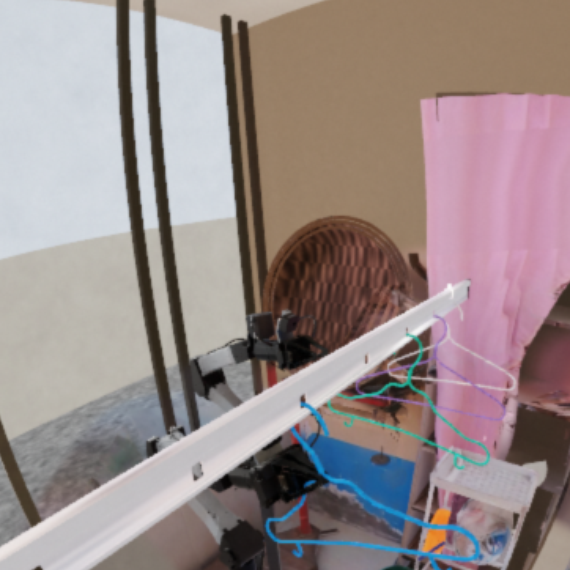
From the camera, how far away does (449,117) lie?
1.246 metres

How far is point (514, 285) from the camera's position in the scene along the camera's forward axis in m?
1.176

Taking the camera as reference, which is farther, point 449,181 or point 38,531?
point 449,181

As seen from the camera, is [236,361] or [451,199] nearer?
[236,361]

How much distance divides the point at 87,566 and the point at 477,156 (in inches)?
55.00

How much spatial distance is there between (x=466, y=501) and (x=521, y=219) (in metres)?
0.948

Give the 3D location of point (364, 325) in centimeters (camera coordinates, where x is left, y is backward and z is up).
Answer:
(-35.1, -183.2, -17.2)

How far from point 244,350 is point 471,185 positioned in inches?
34.63

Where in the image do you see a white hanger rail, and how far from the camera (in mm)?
[150, 488], 326 mm

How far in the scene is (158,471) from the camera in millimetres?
325

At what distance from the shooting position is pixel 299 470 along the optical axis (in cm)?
53.2

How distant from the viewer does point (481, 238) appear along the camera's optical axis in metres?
1.252

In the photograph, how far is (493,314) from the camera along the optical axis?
4.074 ft

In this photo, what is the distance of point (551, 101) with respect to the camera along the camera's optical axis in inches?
40.39

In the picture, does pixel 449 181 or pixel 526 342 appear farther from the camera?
pixel 449 181

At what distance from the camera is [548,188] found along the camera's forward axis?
3.578ft

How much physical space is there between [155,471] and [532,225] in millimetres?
1249

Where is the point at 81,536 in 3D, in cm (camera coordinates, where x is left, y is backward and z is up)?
(16.9, -26.4, -19.1)
